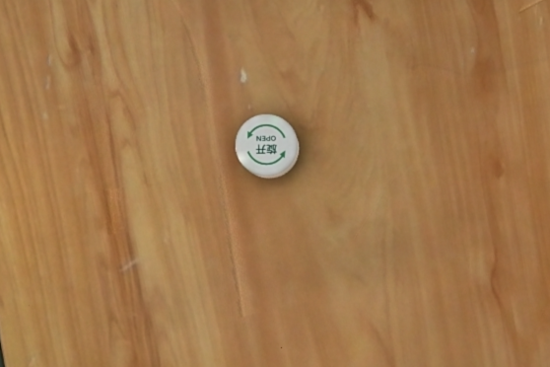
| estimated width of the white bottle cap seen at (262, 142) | 30 mm |
